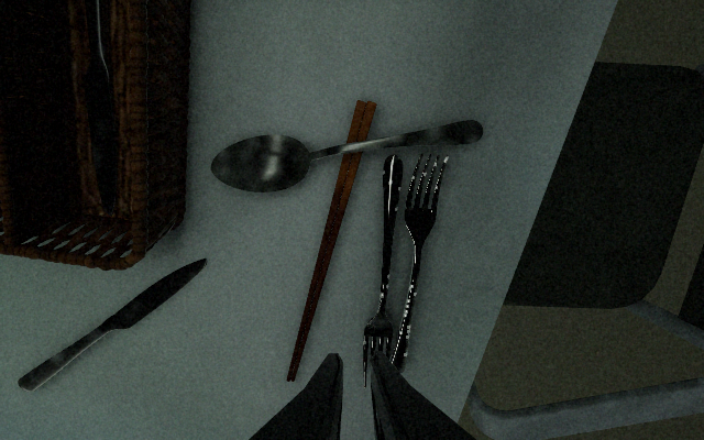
Can you tell how far the silver spoon located at (273, 162) is from the camera? (in cm) Number only. 21.4
Tell me the distance between the camera and the silver fork located at (393, 186). (in cm) Number only. 21.3
Work out how far the brown wicker cutlery tray located at (152, 161) is from the camera's viewpoint. (in cm) Number only. 17.8
